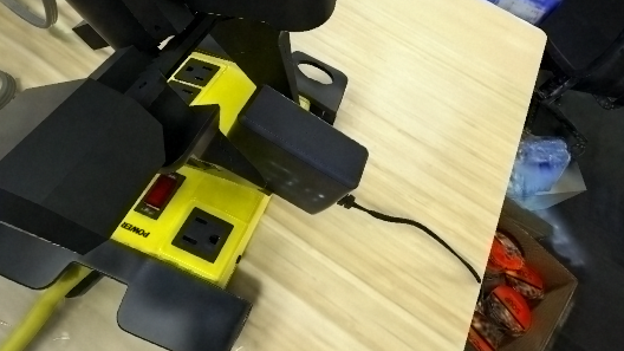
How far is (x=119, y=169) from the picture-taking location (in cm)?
8.5

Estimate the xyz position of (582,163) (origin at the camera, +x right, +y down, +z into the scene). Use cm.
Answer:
(136.1, -6.5, 153.7)

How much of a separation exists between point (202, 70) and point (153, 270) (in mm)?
155

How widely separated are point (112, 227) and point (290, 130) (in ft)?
0.312

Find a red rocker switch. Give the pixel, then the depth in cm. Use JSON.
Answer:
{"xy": [160, 188], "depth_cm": 20.4}

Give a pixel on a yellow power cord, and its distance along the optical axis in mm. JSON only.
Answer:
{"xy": [52, 293], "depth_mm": 188}

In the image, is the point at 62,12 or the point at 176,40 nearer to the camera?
the point at 176,40

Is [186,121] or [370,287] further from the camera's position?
[370,287]

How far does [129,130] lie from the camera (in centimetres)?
8.6

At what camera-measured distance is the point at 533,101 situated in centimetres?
146.8

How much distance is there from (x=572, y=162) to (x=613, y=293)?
1.740 ft

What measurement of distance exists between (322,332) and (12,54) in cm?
35.4

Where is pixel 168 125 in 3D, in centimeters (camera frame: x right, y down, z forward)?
(-4.9, -1.7, 10.7)

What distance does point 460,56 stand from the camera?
0.389 metres

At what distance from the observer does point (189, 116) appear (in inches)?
4.46

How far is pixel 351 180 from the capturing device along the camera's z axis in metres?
0.168

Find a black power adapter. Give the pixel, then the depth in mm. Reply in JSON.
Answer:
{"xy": [285, 148], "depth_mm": 161}

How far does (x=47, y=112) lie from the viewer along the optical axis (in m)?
0.080

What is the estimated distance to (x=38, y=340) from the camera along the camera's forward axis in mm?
199

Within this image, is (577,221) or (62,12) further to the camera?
(577,221)
